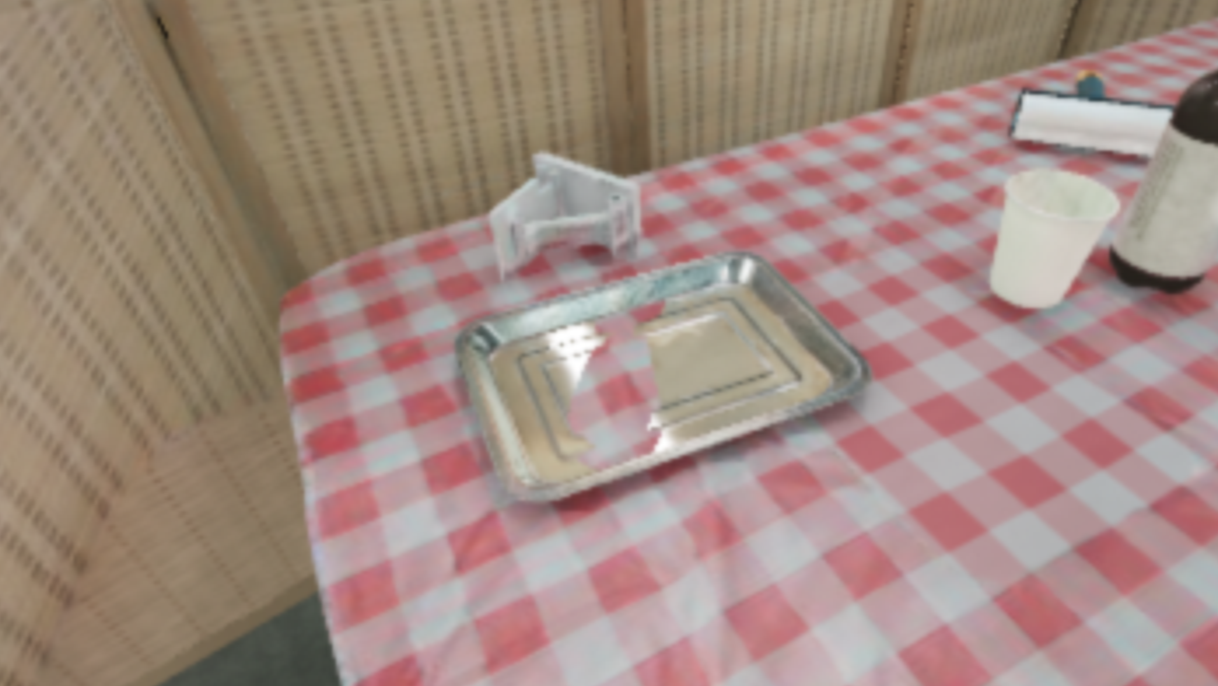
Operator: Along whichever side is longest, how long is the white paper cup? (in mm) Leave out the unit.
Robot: 102
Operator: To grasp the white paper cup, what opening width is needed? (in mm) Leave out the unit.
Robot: 63
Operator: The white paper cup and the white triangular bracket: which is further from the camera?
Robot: white triangular bracket
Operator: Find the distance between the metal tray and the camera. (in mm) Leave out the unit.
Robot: 514
